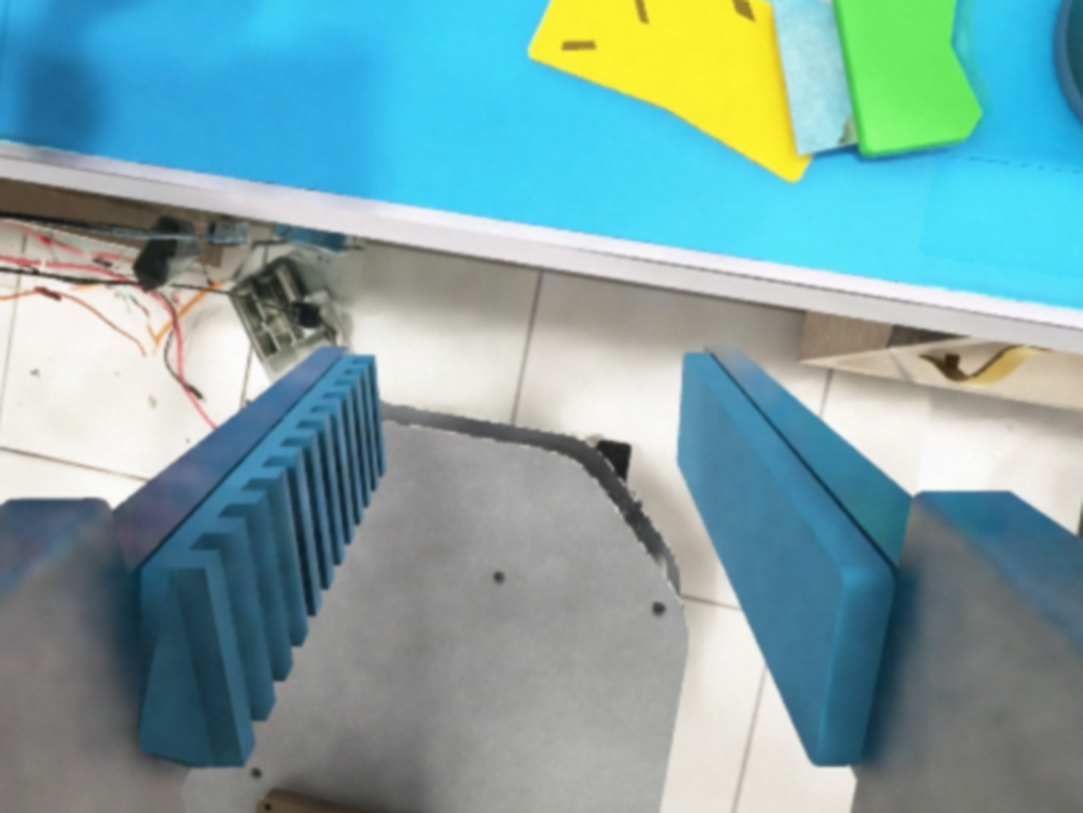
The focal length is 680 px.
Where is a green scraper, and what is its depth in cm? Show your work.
Location: (902, 93)
Endpoints: (782, 73), (951, 46)
Size in pixels = √((951 - 782)² + (73 - 46)²) = 171 px
Real size ≈ 3.8 cm
Distance = focal length · real size / size in pixels = 680 · 3.8 / 171 = 15.1 cm
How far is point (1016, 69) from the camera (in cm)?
15.7
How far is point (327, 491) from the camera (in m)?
0.066
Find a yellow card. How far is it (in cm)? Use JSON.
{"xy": [597, 29], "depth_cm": 16.9}
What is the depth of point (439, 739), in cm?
60.3
